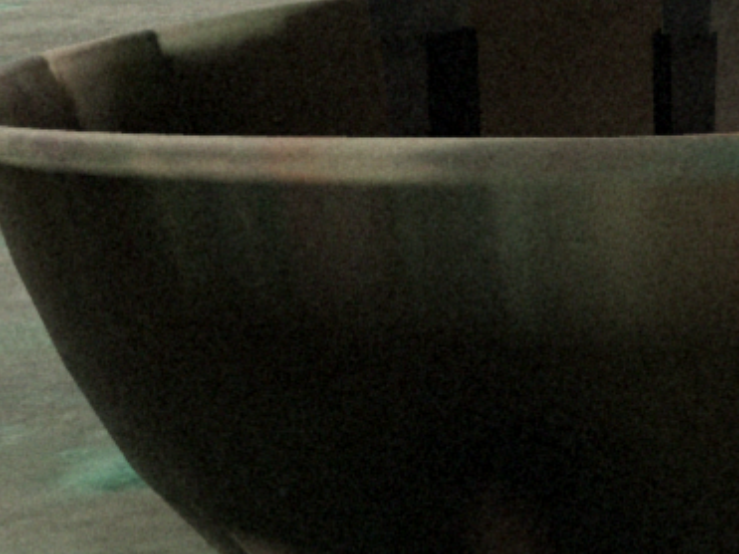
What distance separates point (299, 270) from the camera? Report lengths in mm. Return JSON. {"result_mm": 362}
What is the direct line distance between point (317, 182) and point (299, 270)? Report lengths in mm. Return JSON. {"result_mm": 16}
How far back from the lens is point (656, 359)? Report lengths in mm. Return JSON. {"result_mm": 342}
